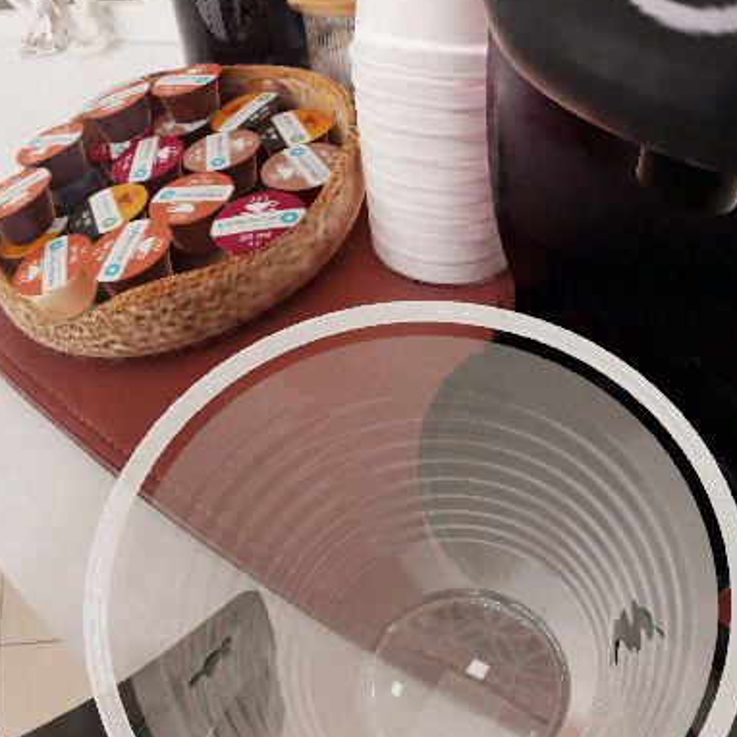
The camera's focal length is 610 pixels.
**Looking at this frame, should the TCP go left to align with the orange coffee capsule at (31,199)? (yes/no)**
yes

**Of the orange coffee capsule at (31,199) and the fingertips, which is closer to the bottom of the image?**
the fingertips

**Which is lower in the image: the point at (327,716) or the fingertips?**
the point at (327,716)

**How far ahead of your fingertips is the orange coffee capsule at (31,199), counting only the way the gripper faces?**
0.196 m

